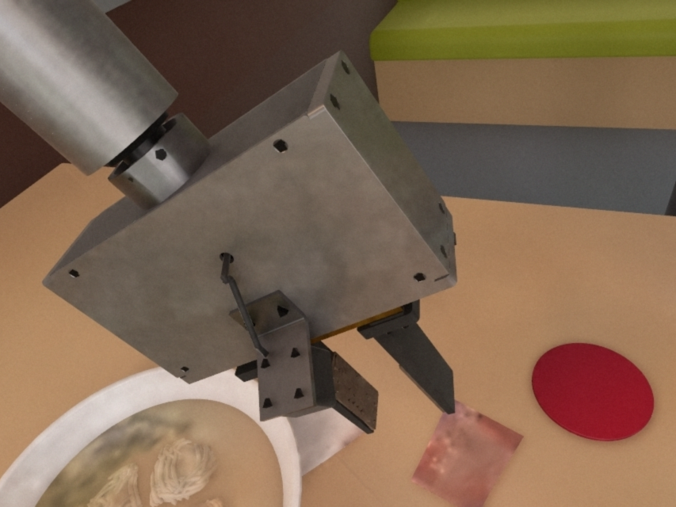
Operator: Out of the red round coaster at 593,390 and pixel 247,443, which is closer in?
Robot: pixel 247,443
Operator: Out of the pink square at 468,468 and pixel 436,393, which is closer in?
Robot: pixel 436,393
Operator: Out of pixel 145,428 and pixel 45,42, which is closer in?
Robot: pixel 45,42
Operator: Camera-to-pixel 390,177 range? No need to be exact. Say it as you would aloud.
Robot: sixteen centimetres
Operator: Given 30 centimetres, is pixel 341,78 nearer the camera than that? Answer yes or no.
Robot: yes
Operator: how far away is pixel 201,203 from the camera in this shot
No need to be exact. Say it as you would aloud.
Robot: seventeen centimetres
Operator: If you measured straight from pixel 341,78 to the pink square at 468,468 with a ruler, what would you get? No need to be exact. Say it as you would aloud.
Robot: thirty-three centimetres
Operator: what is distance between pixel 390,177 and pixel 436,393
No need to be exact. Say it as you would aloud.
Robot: thirteen centimetres
